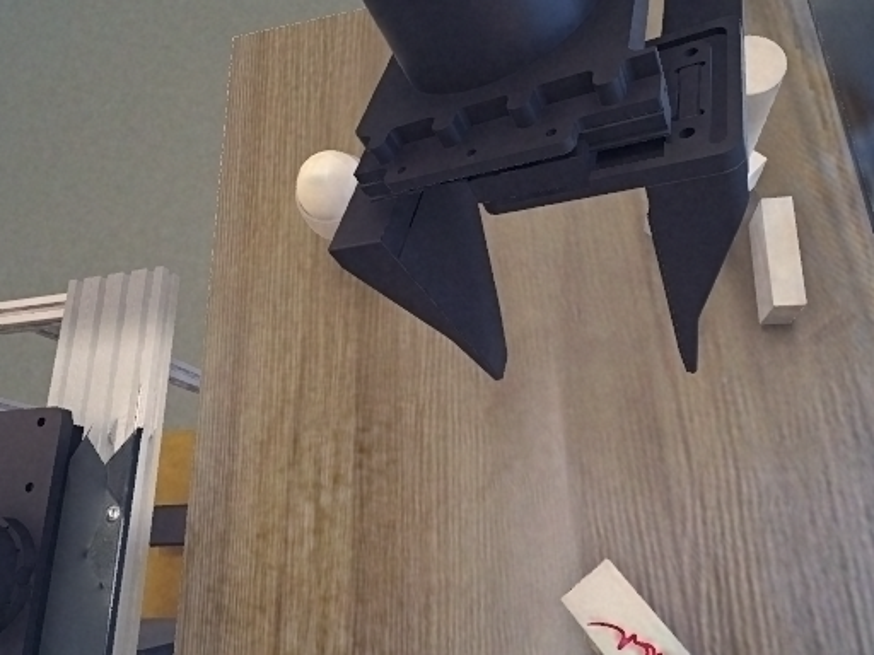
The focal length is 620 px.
**Let me check the distance from the flat wooden block near 632,626 to the wooden block near 789,295. Give it in centimeters. Tell me briefly.**
About 17.7 cm apart.

**For a 5 cm opening, is the wooden block near 789,295 narrow enough? Answer yes or no.**
Yes

**Which is closest to the camera between the flat wooden block near 632,626 and the wooden block near 789,295? Tell me briefly.**
The flat wooden block is nearer.

